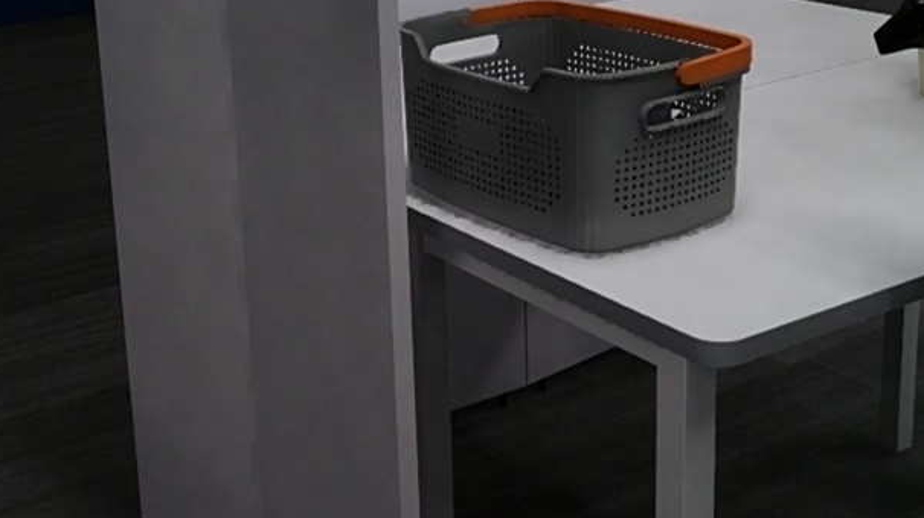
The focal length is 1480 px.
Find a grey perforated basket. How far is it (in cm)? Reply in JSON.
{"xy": [539, 52], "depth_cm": 185.4}
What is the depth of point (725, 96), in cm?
154.0
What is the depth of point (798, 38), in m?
2.38
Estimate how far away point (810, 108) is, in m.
2.00
